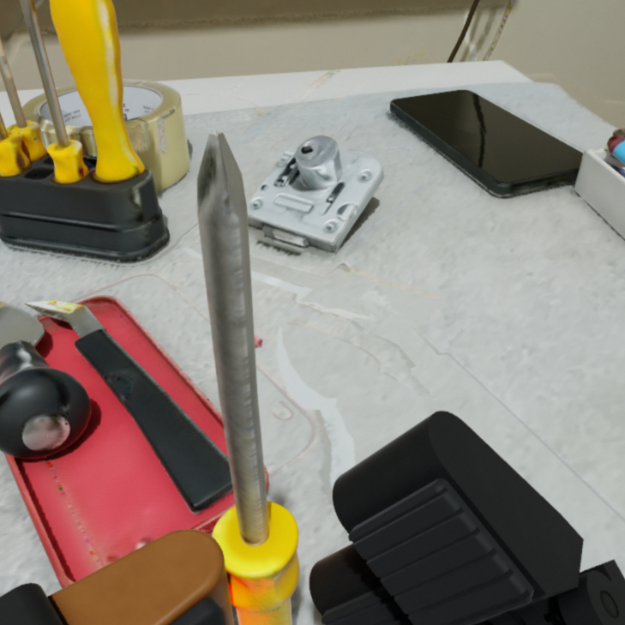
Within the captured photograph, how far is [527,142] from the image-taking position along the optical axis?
422 mm

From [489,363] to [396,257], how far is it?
9.0cm

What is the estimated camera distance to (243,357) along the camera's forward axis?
8.1 cm

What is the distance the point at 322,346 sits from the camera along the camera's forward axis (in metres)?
0.27

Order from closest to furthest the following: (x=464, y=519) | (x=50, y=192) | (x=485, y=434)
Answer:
1. (x=464, y=519)
2. (x=485, y=434)
3. (x=50, y=192)

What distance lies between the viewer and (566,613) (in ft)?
0.29

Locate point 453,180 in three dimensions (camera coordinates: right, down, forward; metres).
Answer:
(0.094, -0.089, 0.402)

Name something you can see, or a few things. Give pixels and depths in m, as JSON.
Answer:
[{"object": "black smartphone", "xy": [442, 117], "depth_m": 0.461}, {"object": "slim knife", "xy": [194, 481], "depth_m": 0.207}, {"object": "silver door lock", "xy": [314, 206], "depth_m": 0.340}, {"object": "black screwdriver stand", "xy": [53, 226], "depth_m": 0.326}, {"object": "big yellow screwdriver", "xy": [96, 24], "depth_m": 0.267}]

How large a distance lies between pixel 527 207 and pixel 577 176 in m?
0.04

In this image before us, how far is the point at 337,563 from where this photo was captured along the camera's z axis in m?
0.12

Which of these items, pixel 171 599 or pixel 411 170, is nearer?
pixel 171 599

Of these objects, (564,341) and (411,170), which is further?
(411,170)

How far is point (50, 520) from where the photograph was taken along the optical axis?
202 mm

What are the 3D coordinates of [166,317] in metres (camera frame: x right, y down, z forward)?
(-0.071, 0.003, 0.291)

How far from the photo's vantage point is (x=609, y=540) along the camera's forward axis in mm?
198

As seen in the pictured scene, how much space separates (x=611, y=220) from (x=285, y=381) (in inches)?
8.84

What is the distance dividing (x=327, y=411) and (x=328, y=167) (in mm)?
150

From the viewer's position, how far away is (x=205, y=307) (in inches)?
11.69
